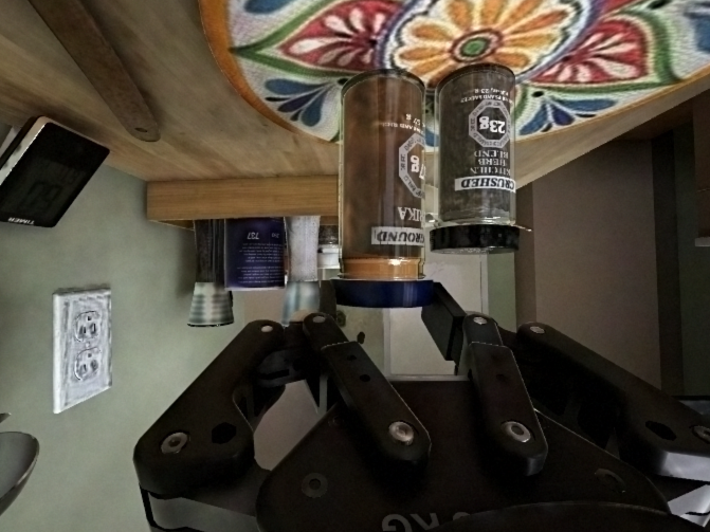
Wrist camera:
* **sideways offset of the wooden spoon at (111, 77) from fingertips (centimeters):** left by 14.8
* **the small black timer at (44, 161) alignment move from the tool axis (centimeters):** left by 24.0, up by 6.1
* **wrist-cam end effector alignment to the wooden spice tray at (291, 202) (centimeters):** left by 6.7, up by 0.1
* **Up or down in image to aim the fingers at the wooden spoon at (111, 77):** up
